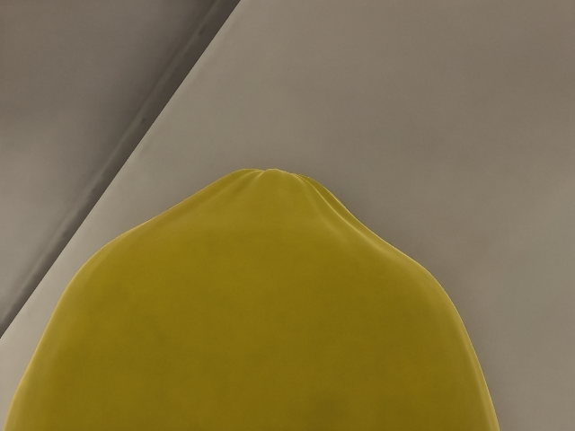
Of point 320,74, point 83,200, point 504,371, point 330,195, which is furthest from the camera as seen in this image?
point 83,200

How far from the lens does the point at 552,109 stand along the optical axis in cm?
14.9

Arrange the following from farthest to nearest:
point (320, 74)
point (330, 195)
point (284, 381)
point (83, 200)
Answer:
point (83, 200) → point (320, 74) → point (330, 195) → point (284, 381)

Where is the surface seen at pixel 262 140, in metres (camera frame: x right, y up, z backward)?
(-0.006, 0.019, -0.169)

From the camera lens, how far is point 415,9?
161mm

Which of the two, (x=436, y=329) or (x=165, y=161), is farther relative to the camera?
(x=165, y=161)

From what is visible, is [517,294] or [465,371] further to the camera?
[517,294]

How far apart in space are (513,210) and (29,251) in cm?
12.9

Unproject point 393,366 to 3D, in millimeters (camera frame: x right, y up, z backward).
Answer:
(10, -15, -65)

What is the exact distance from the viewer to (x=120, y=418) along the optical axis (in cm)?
6.0

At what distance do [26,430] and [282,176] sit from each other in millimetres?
43

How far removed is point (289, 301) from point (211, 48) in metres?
0.125

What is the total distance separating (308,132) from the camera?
16.5 cm

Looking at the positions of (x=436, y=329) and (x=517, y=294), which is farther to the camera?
(x=517, y=294)

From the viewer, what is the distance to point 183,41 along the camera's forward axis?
0.186m

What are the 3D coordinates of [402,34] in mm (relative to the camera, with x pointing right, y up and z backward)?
(28, 44, -161)

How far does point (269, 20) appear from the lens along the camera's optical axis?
0.564 ft

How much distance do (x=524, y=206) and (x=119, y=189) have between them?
0.104 m

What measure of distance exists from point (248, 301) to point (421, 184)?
99mm

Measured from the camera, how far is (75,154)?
17.6 centimetres

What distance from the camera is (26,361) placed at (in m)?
0.181

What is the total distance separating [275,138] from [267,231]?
98mm

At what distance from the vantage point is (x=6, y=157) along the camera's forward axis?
15.6cm
